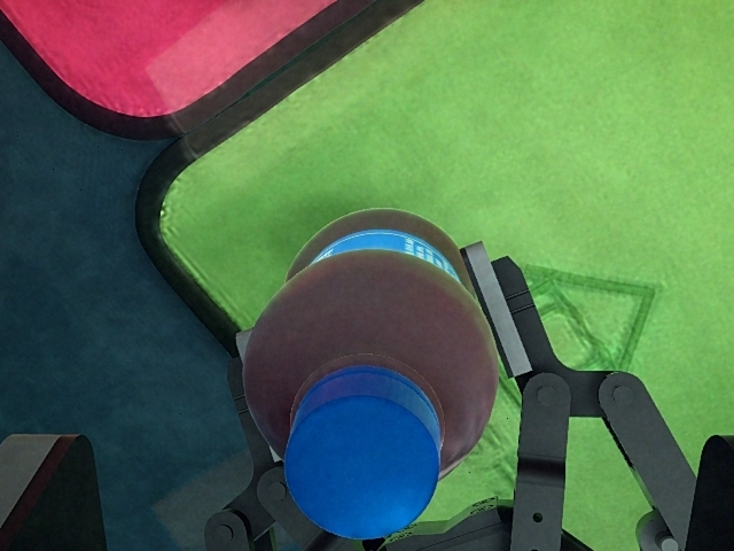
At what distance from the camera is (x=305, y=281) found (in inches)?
7.71

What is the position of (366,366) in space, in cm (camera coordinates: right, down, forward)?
(0.0, 1.8, 16.7)

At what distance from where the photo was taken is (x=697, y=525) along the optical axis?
0.086 meters

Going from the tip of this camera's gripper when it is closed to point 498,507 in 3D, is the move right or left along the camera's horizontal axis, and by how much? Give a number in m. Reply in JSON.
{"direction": "right", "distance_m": 0.031}

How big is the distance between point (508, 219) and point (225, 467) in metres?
0.164

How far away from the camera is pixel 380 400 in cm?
15.3

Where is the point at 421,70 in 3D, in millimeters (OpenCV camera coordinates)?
(19, -73, 302)

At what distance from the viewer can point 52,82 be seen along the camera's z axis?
0.990ft

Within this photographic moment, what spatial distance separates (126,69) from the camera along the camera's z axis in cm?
30.0

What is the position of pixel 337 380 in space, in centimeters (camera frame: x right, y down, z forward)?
(-0.6, 2.0, 16.3)

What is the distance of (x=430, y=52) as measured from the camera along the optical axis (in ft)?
0.982

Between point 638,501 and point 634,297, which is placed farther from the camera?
point 638,501

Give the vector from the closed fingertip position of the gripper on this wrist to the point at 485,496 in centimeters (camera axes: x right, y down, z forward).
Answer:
(4.9, 7.2, 28.6)

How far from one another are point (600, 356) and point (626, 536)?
3.69 inches

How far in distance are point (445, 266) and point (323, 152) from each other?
90 millimetres

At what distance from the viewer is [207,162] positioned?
0.315 m

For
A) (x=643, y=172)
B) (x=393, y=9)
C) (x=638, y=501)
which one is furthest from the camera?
(x=638, y=501)

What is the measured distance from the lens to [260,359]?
19.1 centimetres

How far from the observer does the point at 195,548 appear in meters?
0.387

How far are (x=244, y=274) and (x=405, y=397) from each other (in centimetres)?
18.4

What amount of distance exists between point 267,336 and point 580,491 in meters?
0.229

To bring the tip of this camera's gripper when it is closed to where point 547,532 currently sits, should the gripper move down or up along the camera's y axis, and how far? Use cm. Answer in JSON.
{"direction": "down", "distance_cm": 3.9}

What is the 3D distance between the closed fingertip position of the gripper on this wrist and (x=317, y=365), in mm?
95

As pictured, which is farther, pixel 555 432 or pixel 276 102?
pixel 276 102

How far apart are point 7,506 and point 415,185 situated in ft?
0.846

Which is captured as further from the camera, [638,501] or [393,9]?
[638,501]

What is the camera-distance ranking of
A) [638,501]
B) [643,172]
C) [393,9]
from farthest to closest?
[638,501]
[643,172]
[393,9]
